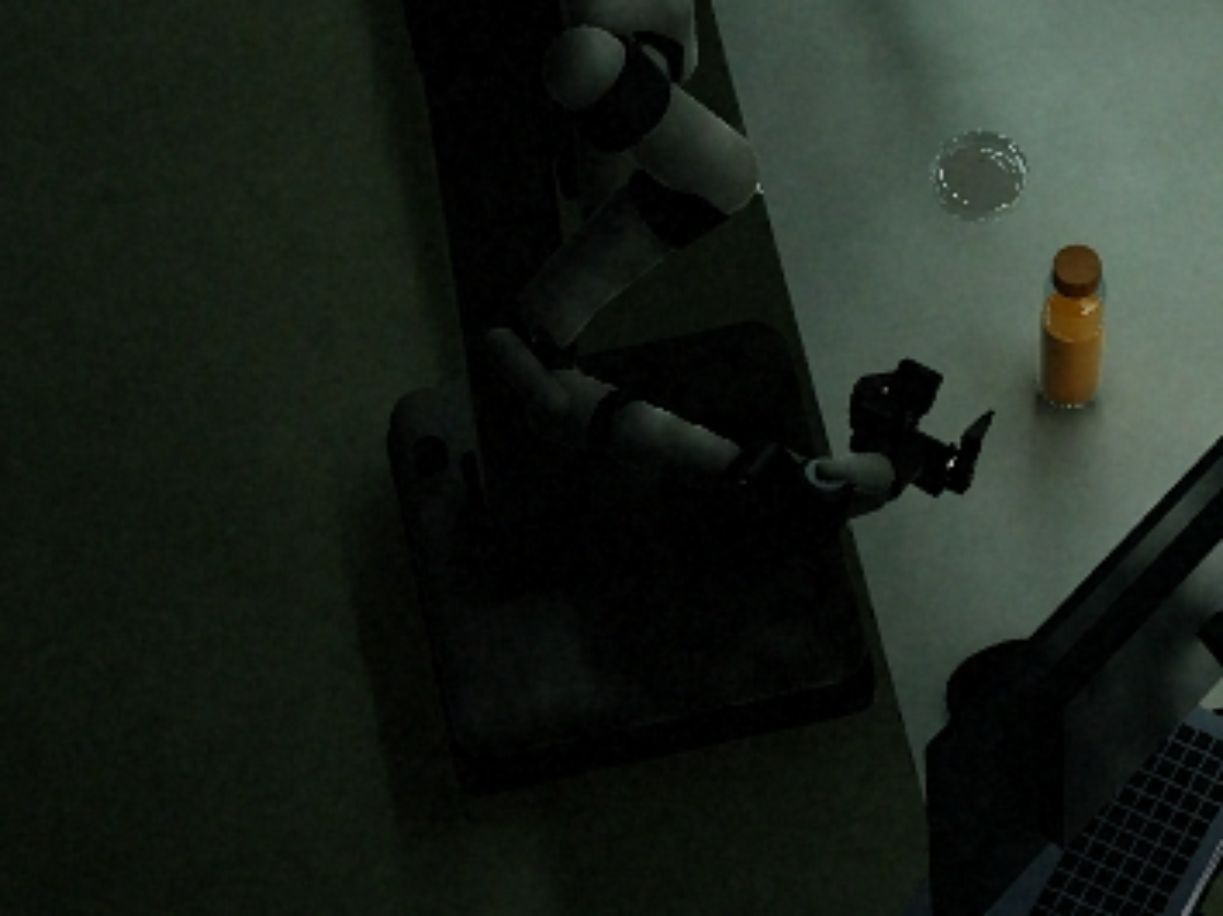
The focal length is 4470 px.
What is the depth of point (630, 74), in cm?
412.2
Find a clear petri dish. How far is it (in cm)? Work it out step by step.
Location: (989, 184)
Opposite edges: (930, 178), (1028, 178)
Apparent span = 1028 - 930 = 98 px
Actual span ≈ 10.3 cm
Distance from the camera = focal length * actual span / apparent span = 4470 * 10.3 / 98 = 469.8 cm
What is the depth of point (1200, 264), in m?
4.664
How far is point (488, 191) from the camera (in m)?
4.417
